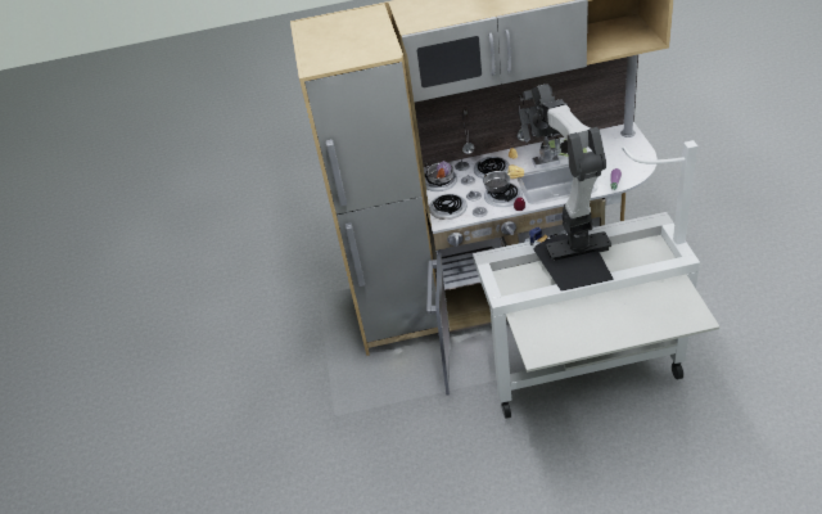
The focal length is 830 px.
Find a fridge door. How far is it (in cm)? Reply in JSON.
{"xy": [401, 284], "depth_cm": 298.2}
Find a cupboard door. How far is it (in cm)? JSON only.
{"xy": [522, 35], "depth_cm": 256.2}
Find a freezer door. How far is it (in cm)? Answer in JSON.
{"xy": [361, 135], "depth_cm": 254.7}
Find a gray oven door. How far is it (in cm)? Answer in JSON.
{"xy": [445, 347], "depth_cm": 290.0}
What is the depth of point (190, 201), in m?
4.088
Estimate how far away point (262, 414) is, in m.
3.044
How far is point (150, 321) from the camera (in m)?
3.484
